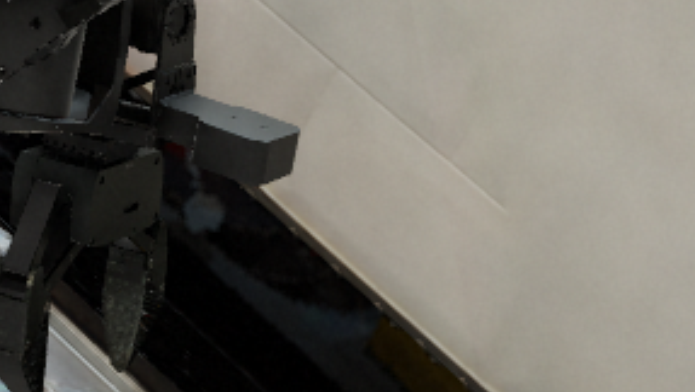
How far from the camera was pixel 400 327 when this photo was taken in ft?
6.639

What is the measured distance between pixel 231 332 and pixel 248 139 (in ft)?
1.128

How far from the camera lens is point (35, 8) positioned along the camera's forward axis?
1.556 m

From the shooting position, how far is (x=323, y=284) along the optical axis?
2053 millimetres

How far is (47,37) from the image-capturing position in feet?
5.107

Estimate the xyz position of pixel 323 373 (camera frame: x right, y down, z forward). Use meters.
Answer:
(-0.016, 0.115, 2.059)

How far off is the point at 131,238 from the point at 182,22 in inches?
5.86

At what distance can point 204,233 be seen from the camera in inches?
82.73

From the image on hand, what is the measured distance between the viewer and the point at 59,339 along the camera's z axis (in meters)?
2.059

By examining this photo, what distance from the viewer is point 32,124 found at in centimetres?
172.7

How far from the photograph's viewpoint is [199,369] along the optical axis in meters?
2.068

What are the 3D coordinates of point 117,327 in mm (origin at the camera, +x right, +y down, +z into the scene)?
(-139, 80, 1932)

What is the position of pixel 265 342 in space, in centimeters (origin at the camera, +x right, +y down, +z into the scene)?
(-5.4, 9.5, 208.3)

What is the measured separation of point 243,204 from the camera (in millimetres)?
2082
